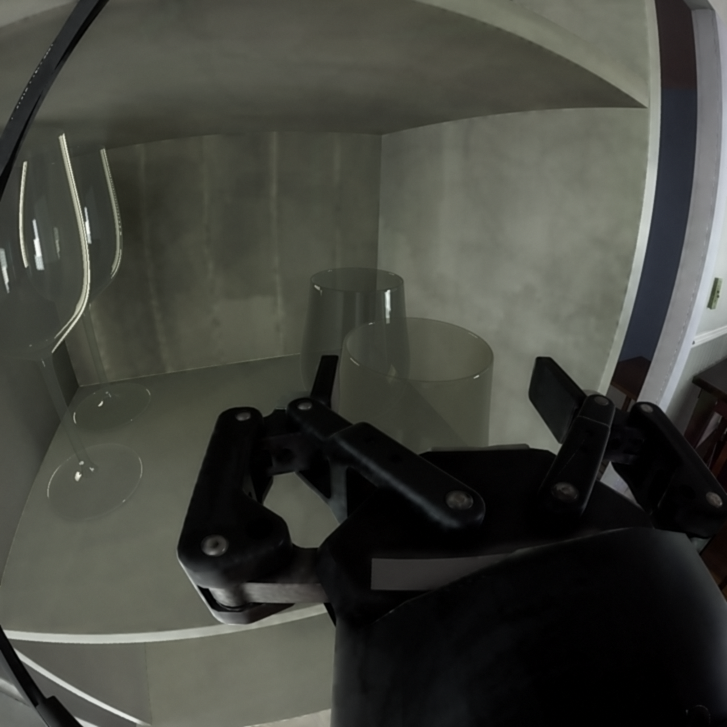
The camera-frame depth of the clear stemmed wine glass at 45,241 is 12.7 centimeters.
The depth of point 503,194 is 20.0 centimeters.
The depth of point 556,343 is 18.4 centimeters.
